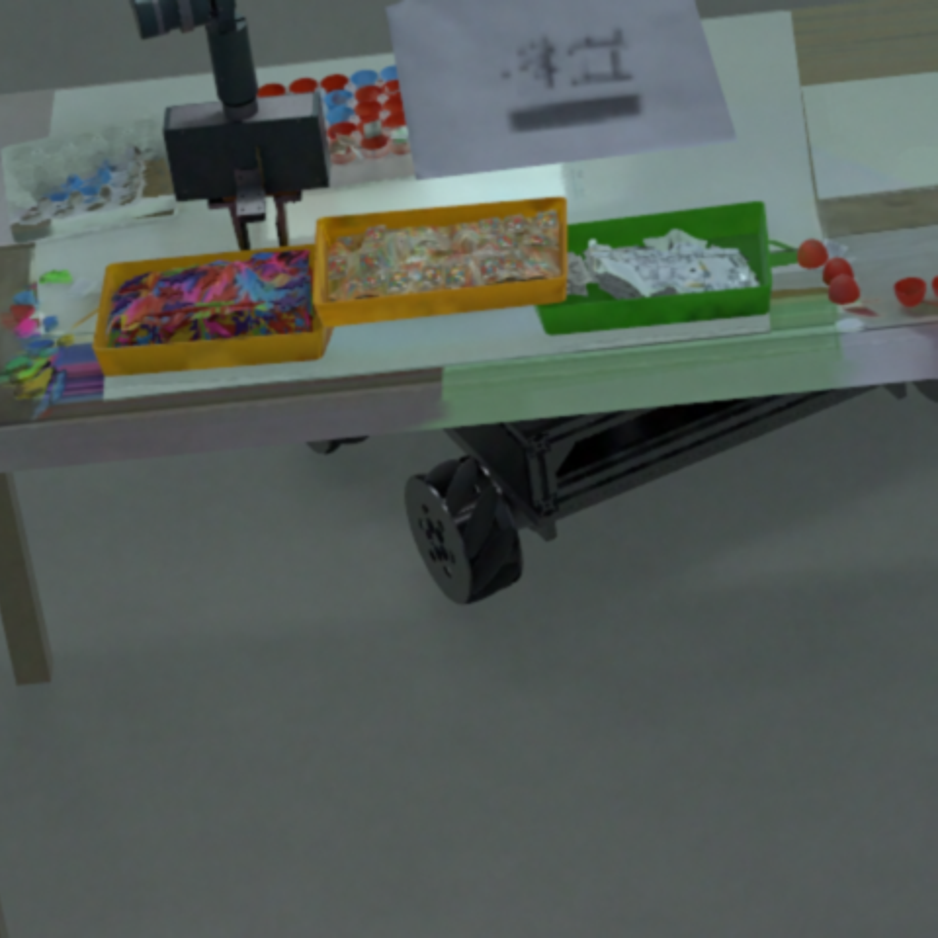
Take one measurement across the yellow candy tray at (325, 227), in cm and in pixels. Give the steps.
Real span ~ 24.2 cm
Edges: (314, 272), (566, 250)
Apparent span = sqrt((566 - 314)**2 + (272 - 250)**2) = 253 px
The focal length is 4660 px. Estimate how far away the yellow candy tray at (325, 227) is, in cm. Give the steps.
Depth = focal length * real span / apparent span = 4660 * 24.2 / 253 = 445.7 cm
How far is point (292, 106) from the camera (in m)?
4.470
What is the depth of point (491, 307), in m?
4.392
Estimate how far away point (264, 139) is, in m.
4.469
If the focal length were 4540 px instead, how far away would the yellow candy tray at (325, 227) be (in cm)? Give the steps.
Depth = focal length * real span / apparent span = 4540 * 24.2 / 253 = 434.3 cm
